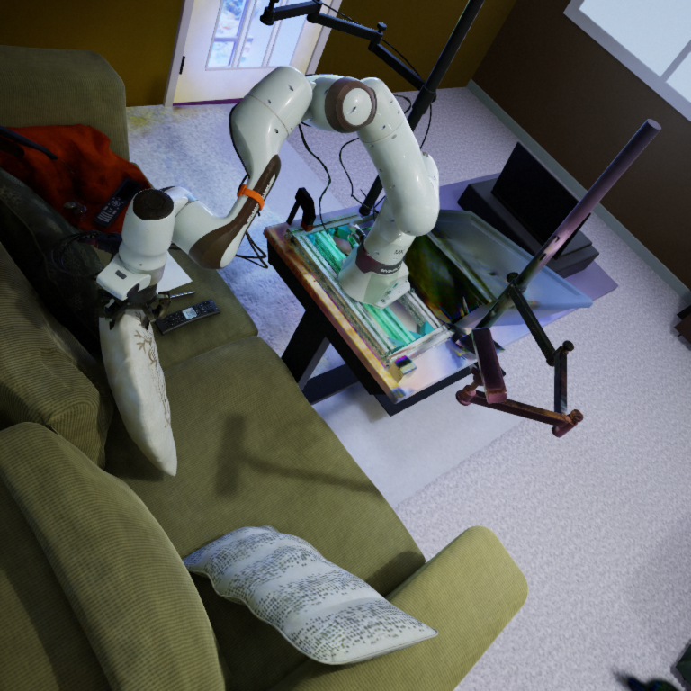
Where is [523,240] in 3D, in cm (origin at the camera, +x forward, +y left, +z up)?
(216.5, -59.9, 35.3)

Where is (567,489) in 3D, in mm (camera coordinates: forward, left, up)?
(2657, -917, -597)

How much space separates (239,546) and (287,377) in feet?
2.031

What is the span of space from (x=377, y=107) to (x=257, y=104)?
0.890ft

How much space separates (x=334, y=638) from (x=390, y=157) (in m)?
0.982

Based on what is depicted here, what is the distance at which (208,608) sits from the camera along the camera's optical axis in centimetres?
146.5

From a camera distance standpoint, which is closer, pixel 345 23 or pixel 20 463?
pixel 20 463

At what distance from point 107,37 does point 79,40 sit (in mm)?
118

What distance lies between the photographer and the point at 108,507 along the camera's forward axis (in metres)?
1.118

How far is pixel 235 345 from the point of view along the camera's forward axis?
1918 millimetres

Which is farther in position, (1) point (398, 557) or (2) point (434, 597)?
(1) point (398, 557)

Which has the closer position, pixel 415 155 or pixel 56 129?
pixel 415 155

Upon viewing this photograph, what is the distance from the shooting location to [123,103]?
81.28 inches

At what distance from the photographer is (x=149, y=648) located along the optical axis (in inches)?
38.41

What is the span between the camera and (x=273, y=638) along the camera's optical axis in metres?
1.479

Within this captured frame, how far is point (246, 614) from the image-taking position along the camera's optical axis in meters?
1.488

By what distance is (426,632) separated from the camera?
118.5cm
